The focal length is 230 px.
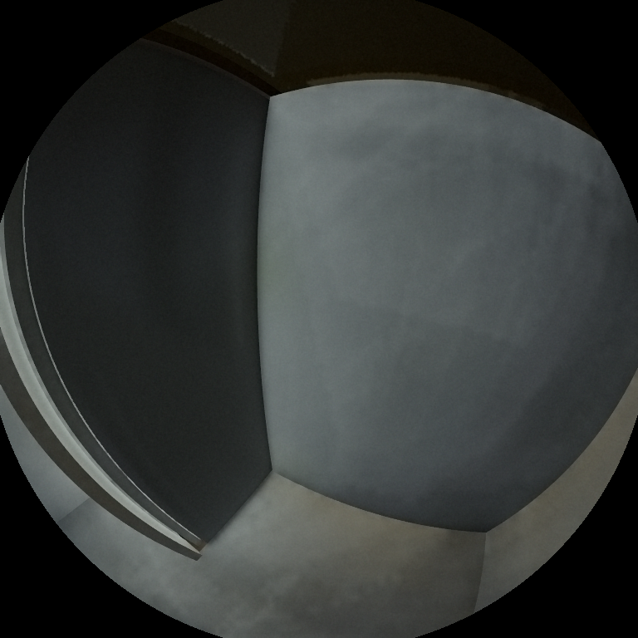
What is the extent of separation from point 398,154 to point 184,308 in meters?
0.265

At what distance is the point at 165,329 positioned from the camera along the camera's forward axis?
0.188 meters

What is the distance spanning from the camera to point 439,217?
0.184 meters

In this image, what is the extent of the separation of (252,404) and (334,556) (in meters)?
0.381

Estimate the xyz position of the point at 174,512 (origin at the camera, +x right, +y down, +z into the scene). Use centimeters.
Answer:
(-21.3, 28.7, 20.4)

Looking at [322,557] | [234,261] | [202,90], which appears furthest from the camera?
[322,557]

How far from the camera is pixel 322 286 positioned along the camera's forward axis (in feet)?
0.862

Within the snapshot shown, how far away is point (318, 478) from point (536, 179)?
1.979 ft

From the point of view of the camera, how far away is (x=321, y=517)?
15.05 inches

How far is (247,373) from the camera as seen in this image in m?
0.329

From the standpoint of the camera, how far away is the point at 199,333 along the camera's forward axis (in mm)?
231

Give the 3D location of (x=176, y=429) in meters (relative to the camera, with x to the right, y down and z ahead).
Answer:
(-0.169, 0.130, 0.214)

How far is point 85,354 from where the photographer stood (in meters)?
0.112

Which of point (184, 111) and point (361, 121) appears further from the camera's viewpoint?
point (361, 121)

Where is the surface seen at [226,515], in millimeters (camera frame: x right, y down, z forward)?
(-193, 410, 326)

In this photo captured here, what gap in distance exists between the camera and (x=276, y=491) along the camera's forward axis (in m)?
0.437

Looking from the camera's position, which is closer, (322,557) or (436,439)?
(436,439)

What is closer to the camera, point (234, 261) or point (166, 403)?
point (166, 403)

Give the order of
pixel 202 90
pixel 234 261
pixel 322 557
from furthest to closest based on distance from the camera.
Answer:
pixel 322 557 → pixel 234 261 → pixel 202 90

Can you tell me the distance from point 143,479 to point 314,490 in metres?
0.409

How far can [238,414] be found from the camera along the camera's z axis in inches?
12.83

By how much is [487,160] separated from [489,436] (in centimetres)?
33.2

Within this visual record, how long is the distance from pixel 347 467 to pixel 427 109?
1.745 ft
